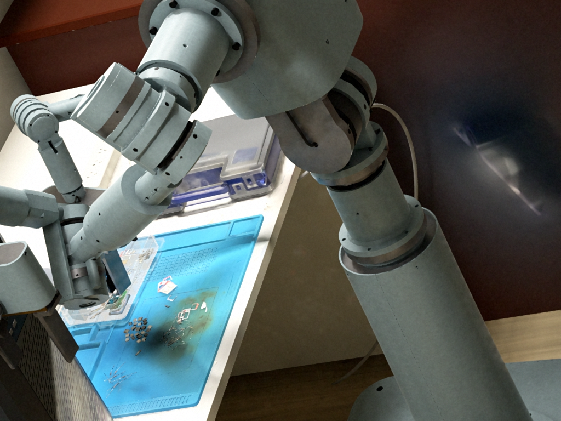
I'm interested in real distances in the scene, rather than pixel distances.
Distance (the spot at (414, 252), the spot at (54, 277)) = 0.57m
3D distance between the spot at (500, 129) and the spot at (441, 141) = 0.12m
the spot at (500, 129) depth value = 3.83m
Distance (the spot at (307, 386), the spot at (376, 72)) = 0.77m
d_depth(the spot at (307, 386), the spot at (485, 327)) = 1.11m
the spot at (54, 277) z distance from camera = 2.76m
